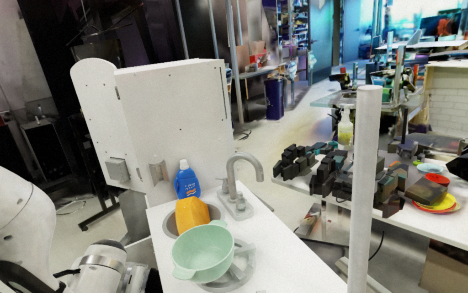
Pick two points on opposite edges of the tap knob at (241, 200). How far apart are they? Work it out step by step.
Real size ≈ 4.8 cm
Edges: (240, 210), (242, 192)
Size in the image = √((242 − 240)² + (210 − 192)²) = 18 px
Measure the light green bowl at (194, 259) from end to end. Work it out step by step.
Real size ≈ 11.7 cm
Edges: (174, 264), (234, 242)
Size in the image = √((234 − 174)² + (264 − 242)²) = 64 px
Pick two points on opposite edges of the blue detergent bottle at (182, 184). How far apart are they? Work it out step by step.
Real size ≈ 7.0 cm
Edges: (174, 187), (198, 181)
Size in the image = √((198 − 174)² + (187 − 181)²) = 25 px
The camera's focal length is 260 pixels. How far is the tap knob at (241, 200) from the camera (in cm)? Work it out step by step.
Depth = focal length × real size / size in the image = 260 × 4.8 / 18 = 69.3 cm
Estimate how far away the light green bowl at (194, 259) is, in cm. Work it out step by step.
Depth = focal length × real size / size in the image = 260 × 11.7 / 64 = 47.5 cm
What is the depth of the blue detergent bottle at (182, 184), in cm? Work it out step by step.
Depth = focal length × real size / size in the image = 260 × 7.0 / 25 = 72.8 cm
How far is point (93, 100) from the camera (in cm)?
97.5
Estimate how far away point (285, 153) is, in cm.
133.0
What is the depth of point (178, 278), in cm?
43.0
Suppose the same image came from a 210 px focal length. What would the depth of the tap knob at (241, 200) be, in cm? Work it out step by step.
Depth = focal length × real size / size in the image = 210 × 4.8 / 18 = 56.0 cm
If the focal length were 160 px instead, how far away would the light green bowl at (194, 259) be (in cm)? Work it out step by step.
Depth = focal length × real size / size in the image = 160 × 11.7 / 64 = 29.2 cm
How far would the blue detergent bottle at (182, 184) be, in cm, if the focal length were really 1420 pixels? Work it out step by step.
Depth = focal length × real size / size in the image = 1420 × 7.0 / 25 = 397.6 cm
